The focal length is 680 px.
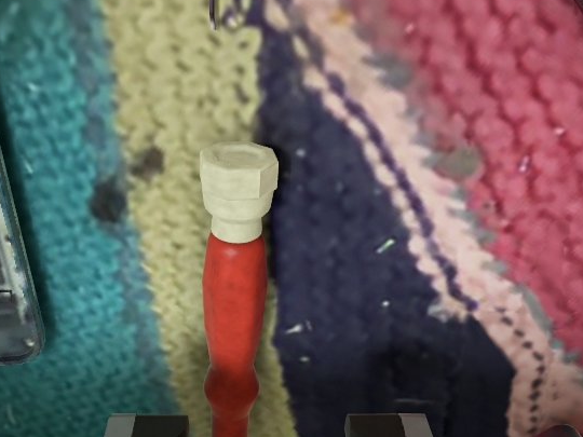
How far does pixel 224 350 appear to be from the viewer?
0.485ft

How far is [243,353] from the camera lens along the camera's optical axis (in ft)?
0.489

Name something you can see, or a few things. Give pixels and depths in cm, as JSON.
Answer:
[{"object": "red screwdriver", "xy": [229, 262], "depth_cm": 13.7}]

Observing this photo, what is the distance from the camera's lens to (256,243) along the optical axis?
13.8 centimetres

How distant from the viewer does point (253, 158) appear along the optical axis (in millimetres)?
134

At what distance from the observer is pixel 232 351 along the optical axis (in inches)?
5.84

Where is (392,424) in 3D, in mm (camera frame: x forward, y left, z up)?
(124, -18, -38)

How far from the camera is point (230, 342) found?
14.7cm

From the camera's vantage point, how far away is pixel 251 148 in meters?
0.137

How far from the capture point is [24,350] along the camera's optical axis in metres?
0.155

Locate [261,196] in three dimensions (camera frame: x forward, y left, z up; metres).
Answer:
(0.131, 0.006, 0.004)
